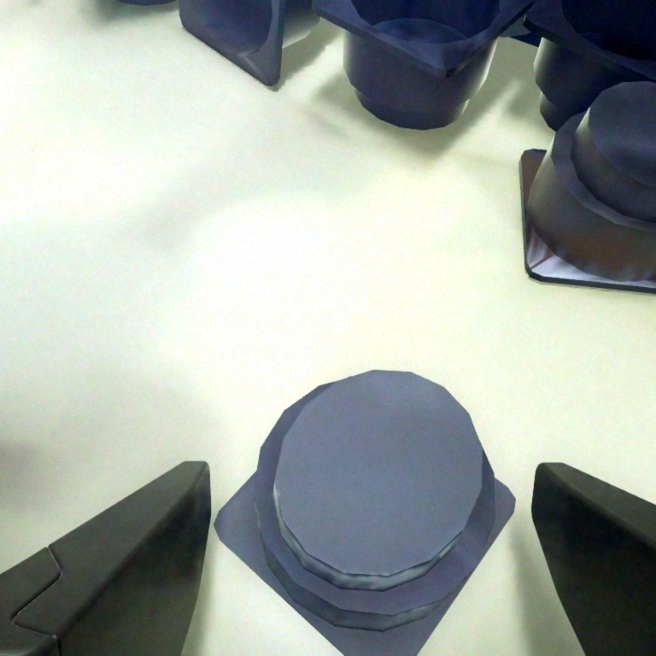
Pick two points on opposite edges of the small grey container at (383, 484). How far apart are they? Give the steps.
Real size ≈ 4.7 cm
Endpoints: (297, 611), (447, 390)
Size in the image = √((447 − 297)² + (611 − 390)²) = 267 px
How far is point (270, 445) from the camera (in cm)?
10.9
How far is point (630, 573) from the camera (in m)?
0.079
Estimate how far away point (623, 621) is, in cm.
8.1
